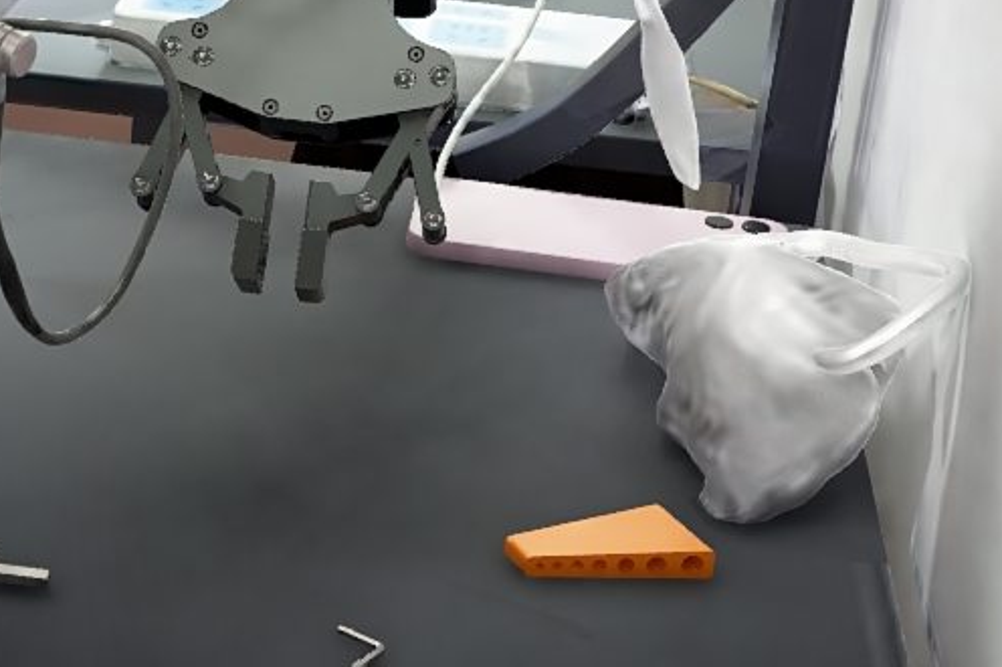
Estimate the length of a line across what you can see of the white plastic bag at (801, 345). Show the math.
Real span ≈ 11.9 cm
Edge pixels: (656, 408), (971, 273)
Span in pixels = sqrt((971 - 656)^2 + (408 - 273)^2) = 343 px
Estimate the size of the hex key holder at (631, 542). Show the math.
Real span ≈ 6.2 cm
Edge pixels: (505, 541), (703, 541)
Span in pixels = 703 - 505 = 198 px
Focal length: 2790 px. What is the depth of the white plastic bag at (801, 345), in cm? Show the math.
Depth = focal length * real span / span in pixels = 2790 * 11.9 / 343 = 96.8 cm
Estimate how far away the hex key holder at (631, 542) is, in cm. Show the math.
Depth = focal length * real span / span in pixels = 2790 * 6.2 / 198 = 87.4 cm
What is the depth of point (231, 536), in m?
0.873
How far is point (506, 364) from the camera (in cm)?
101.0
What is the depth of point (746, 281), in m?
0.936
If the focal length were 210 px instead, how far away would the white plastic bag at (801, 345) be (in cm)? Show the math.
Depth = focal length * real span / span in pixels = 210 * 11.9 / 343 = 7.3 cm
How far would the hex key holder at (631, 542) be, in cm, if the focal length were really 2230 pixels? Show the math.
Depth = focal length * real span / span in pixels = 2230 * 6.2 / 198 = 69.8 cm
